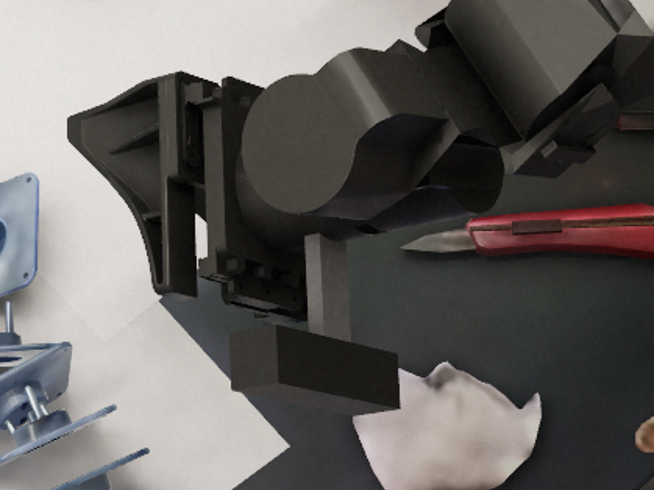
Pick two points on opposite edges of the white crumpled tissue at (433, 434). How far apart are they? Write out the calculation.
Real size ≈ 9.0 cm
Edges: (362, 445), (540, 419)
Apparent size = √((540 - 362)² + (445 - 419)²) = 180 px
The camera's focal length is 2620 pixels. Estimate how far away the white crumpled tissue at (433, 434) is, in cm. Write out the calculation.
Depth = focal length · real size / apparent size = 2620 · 9.0 / 180 = 131.0 cm
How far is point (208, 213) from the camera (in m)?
1.154
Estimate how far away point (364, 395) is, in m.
1.143
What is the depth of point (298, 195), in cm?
105.7
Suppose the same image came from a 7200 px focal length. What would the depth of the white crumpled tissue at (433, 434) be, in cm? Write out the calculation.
Depth = focal length · real size / apparent size = 7200 · 9.0 / 180 = 360.0 cm
